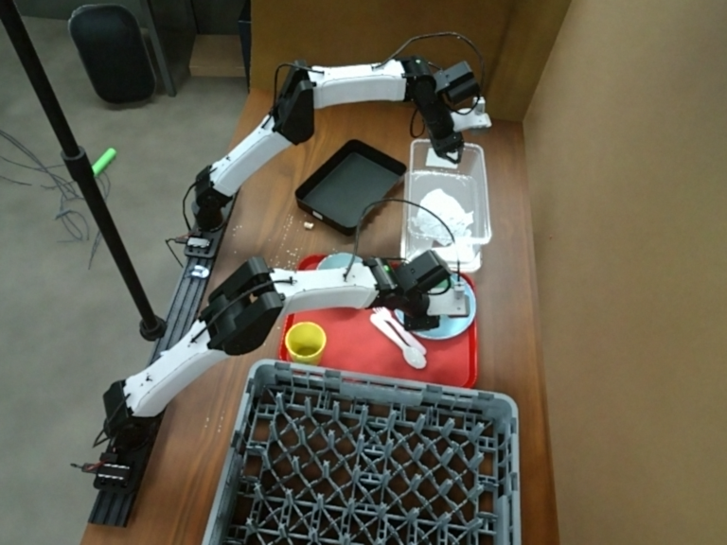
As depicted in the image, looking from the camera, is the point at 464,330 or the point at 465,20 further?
the point at 465,20

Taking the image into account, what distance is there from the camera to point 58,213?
2190mm

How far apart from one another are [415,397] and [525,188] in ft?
2.309

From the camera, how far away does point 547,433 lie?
101.3 cm

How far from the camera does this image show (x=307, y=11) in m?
1.347

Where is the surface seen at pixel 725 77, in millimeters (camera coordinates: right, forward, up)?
(442, 630, 239)

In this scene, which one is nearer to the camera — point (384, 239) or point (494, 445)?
point (494, 445)

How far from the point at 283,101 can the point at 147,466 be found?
0.729 metres

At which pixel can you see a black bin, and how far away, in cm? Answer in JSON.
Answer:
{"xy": [347, 182], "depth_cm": 135.8}

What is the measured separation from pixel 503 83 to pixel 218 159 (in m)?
1.472

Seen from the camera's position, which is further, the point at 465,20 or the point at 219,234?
the point at 465,20

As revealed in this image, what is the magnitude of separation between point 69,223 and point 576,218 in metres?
2.033

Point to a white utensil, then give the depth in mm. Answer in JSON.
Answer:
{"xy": [404, 334], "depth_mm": 1105}

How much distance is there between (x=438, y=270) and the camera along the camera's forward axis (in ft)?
2.944

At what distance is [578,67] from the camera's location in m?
1.136

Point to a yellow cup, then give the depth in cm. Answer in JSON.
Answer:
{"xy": [305, 340], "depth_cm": 106.3}

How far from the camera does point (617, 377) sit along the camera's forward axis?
0.787 meters

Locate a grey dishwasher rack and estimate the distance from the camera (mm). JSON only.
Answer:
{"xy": [510, 526], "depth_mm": 840}

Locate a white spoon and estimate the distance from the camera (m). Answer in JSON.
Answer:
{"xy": [411, 356], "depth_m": 1.083}

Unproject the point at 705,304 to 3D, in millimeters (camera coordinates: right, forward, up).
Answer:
(404, 609, -37)

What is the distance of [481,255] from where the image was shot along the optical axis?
4.101 feet

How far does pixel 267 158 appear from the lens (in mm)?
1063
